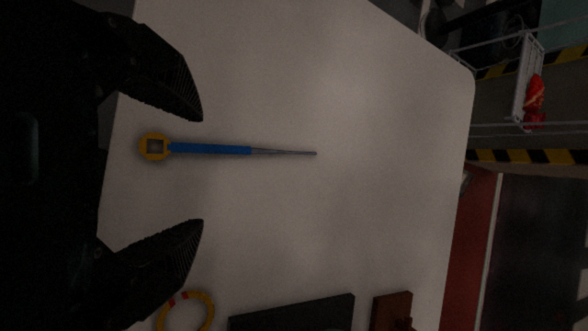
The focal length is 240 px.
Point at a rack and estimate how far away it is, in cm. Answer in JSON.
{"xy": [526, 67], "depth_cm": 143.0}
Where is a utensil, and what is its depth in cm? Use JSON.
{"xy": [188, 149], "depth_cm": 24.2}
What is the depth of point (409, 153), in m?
0.425
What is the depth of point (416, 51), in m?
0.416
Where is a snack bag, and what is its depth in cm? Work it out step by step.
Pixel: (536, 94)
Edge pixels: (530, 112), (539, 76)
Size in pixels = √((539 − 530)² + (112 − 76)²) = 37 px
Actual size ≈ 22.5 cm
Depth = focal length × actual size / size in pixels = 240 × 22.5 / 37 = 145.9 cm
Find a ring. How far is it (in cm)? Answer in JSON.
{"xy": [195, 292], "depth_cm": 25.8}
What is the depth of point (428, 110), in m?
0.443
